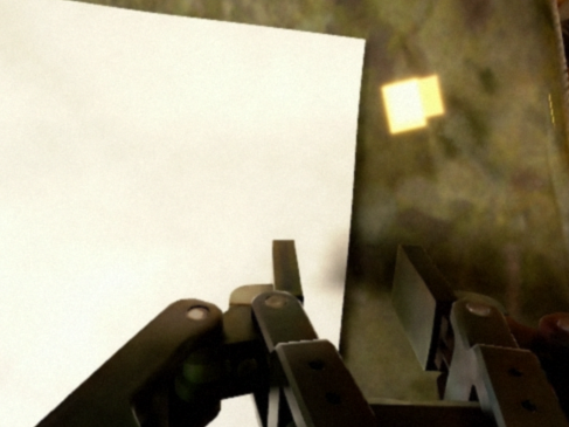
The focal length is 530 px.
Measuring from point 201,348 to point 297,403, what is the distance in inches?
1.33

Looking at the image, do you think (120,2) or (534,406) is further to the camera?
(120,2)

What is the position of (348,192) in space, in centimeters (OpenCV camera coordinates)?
(2.2, -0.7, 18.2)

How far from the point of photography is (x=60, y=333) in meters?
0.192

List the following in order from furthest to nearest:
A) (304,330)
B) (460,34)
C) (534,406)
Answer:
(460,34) > (304,330) > (534,406)

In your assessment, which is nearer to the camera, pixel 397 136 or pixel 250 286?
pixel 250 286

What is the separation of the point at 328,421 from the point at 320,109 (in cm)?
11.7

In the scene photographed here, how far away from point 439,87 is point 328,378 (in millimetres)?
120

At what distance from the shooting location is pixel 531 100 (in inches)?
7.04

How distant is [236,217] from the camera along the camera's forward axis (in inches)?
7.26

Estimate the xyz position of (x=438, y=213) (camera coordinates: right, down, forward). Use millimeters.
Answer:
(53, 0, 185)

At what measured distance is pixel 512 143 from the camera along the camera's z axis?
18.1 cm

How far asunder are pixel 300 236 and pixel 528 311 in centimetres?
8.3

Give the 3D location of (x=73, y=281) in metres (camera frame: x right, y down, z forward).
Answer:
(-0.078, 0.025, 0.189)

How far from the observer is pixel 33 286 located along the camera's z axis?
0.622 feet

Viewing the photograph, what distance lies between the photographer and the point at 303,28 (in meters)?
0.178

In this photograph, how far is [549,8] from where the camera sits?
0.583 feet

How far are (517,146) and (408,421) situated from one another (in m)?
0.118

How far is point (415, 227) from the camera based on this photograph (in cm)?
18.6

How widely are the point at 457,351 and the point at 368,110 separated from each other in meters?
0.090

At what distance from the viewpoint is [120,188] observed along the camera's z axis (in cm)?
18.4

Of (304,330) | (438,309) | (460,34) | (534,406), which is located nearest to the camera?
(534,406)

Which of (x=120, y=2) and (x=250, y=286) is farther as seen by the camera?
(x=120, y=2)
